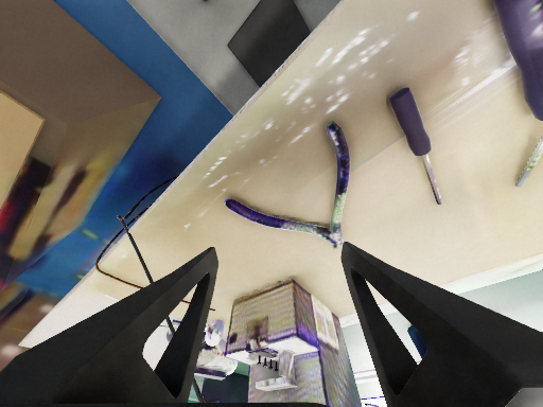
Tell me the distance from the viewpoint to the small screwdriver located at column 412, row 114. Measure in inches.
5.0 inches
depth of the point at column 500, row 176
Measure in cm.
17.2 centimetres
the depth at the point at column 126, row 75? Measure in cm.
69.3 centimetres
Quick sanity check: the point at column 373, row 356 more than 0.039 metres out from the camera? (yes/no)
yes
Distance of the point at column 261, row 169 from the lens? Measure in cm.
16.7 centimetres
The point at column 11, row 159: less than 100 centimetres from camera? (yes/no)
yes
